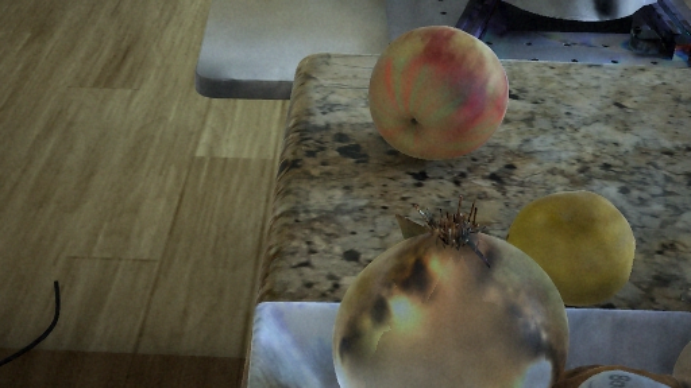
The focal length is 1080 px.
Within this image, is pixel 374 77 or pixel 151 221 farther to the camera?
pixel 151 221

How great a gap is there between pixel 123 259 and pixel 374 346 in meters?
1.827

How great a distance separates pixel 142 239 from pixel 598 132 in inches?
64.38

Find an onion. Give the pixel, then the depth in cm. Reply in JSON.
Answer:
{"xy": [513, 313], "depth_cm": 39.3}

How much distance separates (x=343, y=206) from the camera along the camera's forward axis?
2.040 feet

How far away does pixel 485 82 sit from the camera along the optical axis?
2.050 ft

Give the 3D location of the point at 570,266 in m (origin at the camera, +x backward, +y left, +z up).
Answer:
(-0.514, -0.107, -0.034)

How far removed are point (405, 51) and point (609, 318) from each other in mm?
214

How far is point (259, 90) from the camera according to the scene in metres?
1.007

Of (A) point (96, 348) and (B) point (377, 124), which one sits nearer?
(B) point (377, 124)

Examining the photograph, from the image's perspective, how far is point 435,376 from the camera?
0.391 meters

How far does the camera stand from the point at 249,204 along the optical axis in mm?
2367

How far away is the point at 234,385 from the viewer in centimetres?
185.3

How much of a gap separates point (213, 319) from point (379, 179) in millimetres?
1406

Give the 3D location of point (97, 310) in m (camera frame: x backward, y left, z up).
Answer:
(-2.022, 0.462, -0.218)

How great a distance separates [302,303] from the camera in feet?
1.601

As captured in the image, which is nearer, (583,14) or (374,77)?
(374,77)

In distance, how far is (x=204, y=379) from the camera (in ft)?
6.120
